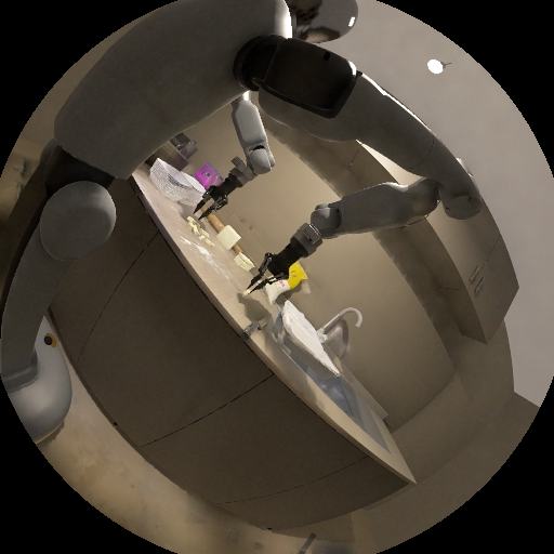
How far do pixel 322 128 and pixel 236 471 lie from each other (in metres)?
0.96

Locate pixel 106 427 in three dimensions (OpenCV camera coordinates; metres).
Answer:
(-0.796, 0.705, 0.511)

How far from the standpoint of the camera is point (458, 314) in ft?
2.94

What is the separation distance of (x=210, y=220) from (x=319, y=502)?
149.2 centimetres

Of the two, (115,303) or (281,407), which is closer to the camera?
(281,407)

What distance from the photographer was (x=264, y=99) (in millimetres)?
177

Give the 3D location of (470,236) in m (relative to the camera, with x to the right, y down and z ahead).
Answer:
(1.005, -0.211, 0.698)

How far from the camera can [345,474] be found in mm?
456

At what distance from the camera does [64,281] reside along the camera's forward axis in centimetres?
53.5

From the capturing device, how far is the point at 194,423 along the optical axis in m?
0.49

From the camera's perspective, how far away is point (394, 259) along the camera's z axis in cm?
100.2

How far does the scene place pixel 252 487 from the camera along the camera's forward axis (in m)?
0.49

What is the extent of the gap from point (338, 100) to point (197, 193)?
0.78 meters

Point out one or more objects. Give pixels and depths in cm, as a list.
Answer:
- large white cheese block (227, 234): 93.6 cm

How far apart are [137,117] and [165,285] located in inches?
16.11

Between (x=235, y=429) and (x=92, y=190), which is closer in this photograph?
(x=92, y=190)

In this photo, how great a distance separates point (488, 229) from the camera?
0.68 m

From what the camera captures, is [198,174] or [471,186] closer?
[471,186]
